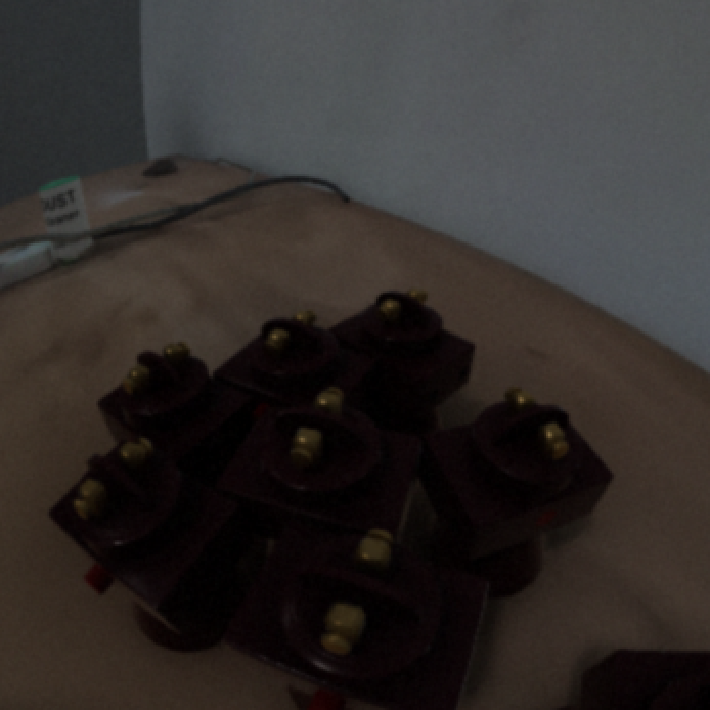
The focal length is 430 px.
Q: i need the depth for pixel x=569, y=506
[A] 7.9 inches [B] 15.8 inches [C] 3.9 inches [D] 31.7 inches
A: C
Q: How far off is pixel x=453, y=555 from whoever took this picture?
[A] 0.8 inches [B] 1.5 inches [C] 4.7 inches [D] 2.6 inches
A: C
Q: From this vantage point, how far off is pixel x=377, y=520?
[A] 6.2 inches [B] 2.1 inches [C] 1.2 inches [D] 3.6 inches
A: D
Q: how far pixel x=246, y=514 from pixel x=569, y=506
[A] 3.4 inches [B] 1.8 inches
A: A
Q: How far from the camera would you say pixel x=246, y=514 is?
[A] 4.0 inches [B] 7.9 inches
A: A
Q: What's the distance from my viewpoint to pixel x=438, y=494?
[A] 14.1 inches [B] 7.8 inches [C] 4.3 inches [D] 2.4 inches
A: C
